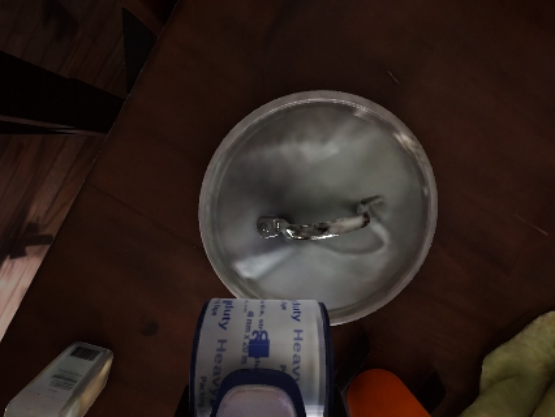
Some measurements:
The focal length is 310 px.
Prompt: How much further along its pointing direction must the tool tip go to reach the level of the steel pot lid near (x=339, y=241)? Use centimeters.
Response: Around 12.0 centimeters to go.

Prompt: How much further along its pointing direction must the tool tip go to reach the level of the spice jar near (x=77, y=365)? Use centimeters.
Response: Around 12.5 centimeters to go.

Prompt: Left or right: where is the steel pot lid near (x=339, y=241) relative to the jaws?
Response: Confirmed: right.

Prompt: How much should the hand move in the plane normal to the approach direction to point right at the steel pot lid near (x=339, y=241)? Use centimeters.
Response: It's 5.9 centimeters right and 3.7 centimeters up in the gripper's frame.

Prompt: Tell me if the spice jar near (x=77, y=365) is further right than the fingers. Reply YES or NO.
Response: NO.

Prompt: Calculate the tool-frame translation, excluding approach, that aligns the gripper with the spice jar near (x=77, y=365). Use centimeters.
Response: Aligning the claw with the spice jar near (x=77, y=365) in the gripper's own frame takes 16.7 centimeters left and 7.8 centimeters down.

